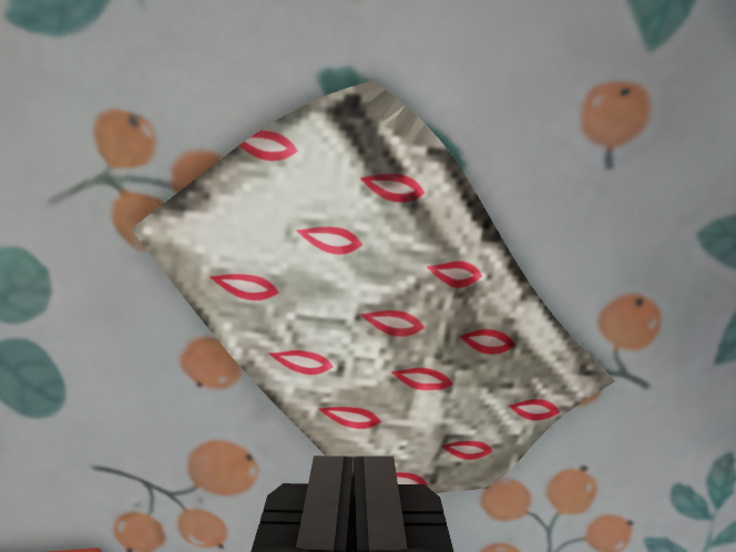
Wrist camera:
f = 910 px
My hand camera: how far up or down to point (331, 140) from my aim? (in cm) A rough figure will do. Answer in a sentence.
It's 6 centimetres up.
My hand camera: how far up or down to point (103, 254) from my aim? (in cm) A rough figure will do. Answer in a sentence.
It's 2 centimetres up.
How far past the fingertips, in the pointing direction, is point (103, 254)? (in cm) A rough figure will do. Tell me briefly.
18 centimetres more.
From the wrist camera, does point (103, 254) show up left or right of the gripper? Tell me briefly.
Left, judging by the image.
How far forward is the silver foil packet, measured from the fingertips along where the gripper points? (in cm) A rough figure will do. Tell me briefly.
About 18 centimetres, forward only.
